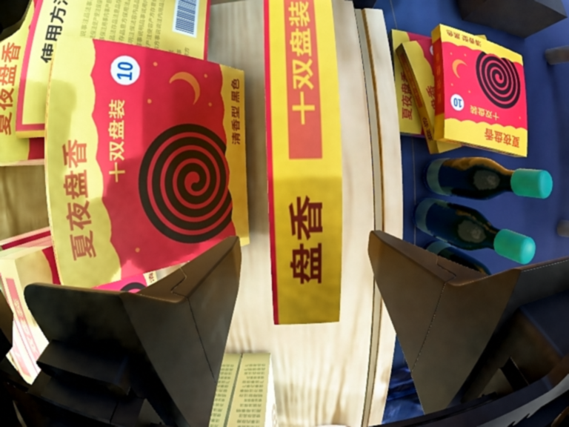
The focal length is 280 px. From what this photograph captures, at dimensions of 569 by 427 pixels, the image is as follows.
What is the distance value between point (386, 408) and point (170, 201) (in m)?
0.430

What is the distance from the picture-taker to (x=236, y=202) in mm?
198

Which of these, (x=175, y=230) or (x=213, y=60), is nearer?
(x=175, y=230)

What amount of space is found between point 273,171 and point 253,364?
7.95 inches

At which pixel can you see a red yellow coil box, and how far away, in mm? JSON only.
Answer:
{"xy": [309, 239], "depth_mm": 87}

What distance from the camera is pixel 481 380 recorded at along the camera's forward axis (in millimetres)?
47

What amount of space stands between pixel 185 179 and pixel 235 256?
0.085 m

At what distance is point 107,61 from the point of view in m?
0.115

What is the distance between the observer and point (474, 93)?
0.792 ft

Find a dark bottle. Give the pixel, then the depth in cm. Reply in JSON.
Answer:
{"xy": [493, 178], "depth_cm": 19.6}

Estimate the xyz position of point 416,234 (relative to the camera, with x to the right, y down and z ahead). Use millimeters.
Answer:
(168, 27, 333)

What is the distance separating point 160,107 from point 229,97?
55mm

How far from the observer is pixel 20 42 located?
0.096 m

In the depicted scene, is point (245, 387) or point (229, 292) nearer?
point (229, 292)

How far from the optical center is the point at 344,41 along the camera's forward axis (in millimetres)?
201

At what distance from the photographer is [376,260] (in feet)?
0.333

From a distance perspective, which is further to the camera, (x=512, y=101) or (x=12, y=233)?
(x=512, y=101)

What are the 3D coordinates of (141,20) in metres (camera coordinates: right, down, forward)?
(-0.096, -0.130, 0.143)

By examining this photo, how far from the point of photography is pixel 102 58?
0.367 feet
